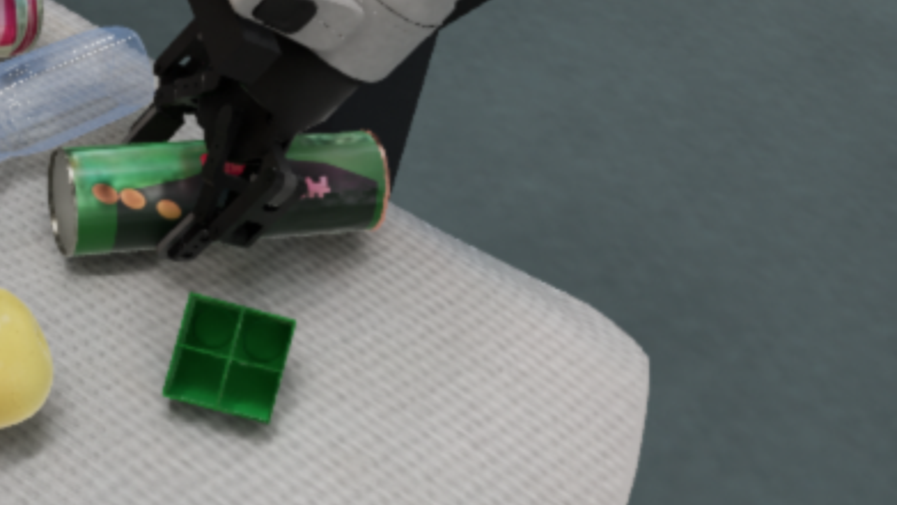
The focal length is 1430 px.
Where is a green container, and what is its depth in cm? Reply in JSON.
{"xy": [225, 340], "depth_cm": 80.3}
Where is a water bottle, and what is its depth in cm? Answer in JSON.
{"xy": [111, 72], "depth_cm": 91.4}
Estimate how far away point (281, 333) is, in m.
0.805
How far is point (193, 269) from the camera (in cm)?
87.0
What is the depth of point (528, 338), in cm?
89.2
